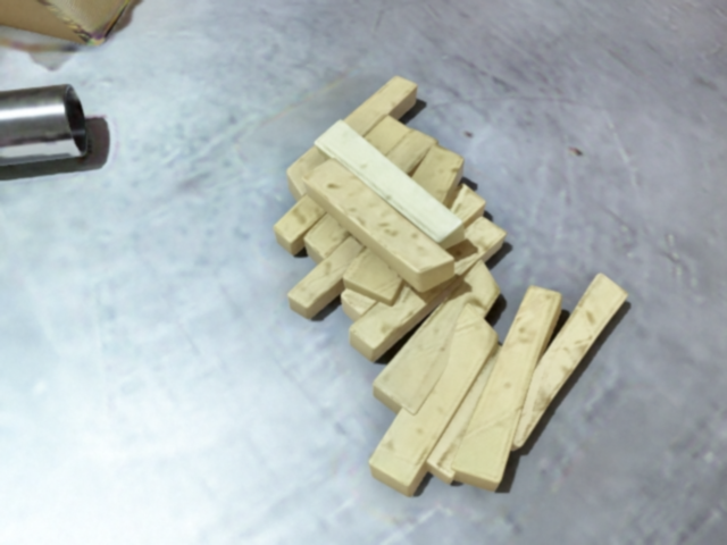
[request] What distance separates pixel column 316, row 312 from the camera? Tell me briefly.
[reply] 24.5 centimeters from the camera.
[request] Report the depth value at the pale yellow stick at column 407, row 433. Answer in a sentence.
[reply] I'd say 21.6 centimeters.
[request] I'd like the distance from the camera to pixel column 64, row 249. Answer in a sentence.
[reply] Its depth is about 25.9 centimeters.
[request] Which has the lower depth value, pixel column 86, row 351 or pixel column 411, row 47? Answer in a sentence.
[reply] The nearer one is pixel column 86, row 351.
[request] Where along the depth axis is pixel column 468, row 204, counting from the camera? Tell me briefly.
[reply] 25.7 centimeters, roughly.
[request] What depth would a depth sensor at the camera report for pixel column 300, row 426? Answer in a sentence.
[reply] It's roughly 22.7 centimeters from the lens.
